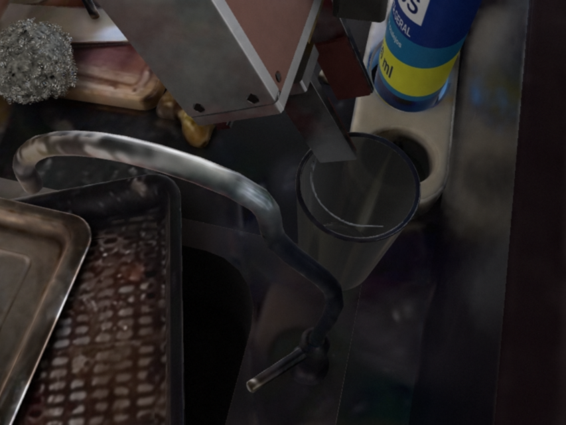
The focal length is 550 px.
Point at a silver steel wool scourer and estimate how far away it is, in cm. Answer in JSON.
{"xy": [47, 61], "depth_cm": 46.2}
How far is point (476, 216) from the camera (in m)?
0.314
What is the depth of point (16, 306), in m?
0.419
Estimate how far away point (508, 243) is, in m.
0.243
